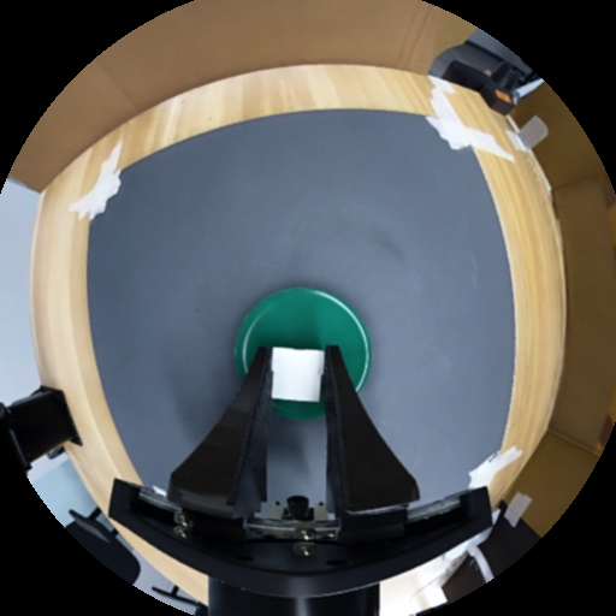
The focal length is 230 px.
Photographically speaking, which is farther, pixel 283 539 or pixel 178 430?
pixel 178 430

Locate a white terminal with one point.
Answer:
(296, 365)

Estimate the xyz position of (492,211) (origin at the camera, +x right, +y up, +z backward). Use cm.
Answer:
(16.8, 8.8, -14.4)

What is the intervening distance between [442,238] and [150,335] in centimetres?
23.5

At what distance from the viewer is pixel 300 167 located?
0.471 ft

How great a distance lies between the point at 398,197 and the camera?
0.144m

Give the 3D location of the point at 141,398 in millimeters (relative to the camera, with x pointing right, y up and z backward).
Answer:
(-143, -78, -147)

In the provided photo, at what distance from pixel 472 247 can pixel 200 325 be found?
0.217 metres

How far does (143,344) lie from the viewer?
0.478 feet

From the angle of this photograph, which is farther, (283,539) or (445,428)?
(445,428)

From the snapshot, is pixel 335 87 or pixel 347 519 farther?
pixel 335 87

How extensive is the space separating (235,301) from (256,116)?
0.162 m

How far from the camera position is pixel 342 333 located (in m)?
0.139

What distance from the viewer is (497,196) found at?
14.4cm

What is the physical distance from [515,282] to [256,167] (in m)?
0.244

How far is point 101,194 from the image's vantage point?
14.3 centimetres

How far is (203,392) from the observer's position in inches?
5.76

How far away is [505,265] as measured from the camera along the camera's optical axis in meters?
0.145
